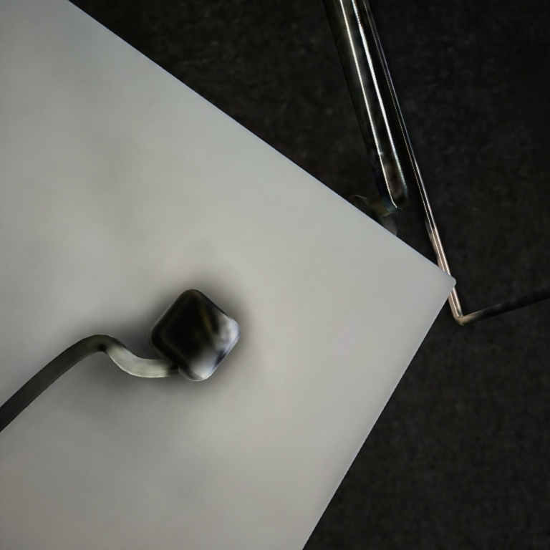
The range offset of the surface at (366, 200) beyond the surface at (10, 540) is 797 millimeters.
From where the picture was taken, the surface at (162, 170) is about 283 millimeters away.
Measured from the camera, the surface at (513, 246) is 1159 millimeters away.
The 3D distance between the surface at (513, 246) and the surface at (200, 483) comes to 942 millimeters.
Between the surface at (50, 225) and the surface at (462, 171), the one lying at greater depth is the surface at (462, 171).
The distance of the surface at (462, 171) from the surface at (50, 225) is about 933 millimeters.
